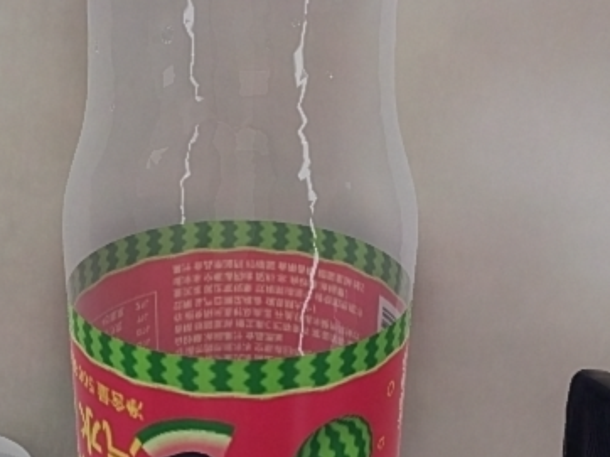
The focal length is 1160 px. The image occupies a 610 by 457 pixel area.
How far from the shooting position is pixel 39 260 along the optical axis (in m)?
0.251

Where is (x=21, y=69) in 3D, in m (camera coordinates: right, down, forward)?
(-0.059, -0.033, 0.238)

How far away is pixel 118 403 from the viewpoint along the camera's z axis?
19.4 cm

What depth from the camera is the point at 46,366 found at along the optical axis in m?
0.260

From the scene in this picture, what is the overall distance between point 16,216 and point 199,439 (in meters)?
0.084

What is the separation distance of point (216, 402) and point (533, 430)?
92 millimetres

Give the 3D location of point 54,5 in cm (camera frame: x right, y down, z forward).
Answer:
(-5.1, -4.5, 23.3)

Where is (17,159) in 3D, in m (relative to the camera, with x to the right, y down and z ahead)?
(-0.061, -0.015, 0.244)

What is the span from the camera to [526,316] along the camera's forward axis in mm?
242

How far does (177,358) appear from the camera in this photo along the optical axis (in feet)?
0.605

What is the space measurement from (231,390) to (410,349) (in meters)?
0.072

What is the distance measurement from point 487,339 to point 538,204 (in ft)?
0.103

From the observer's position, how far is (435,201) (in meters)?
0.237

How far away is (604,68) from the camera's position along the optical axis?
0.224m

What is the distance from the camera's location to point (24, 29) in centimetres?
23.5

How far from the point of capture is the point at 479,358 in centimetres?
24.7
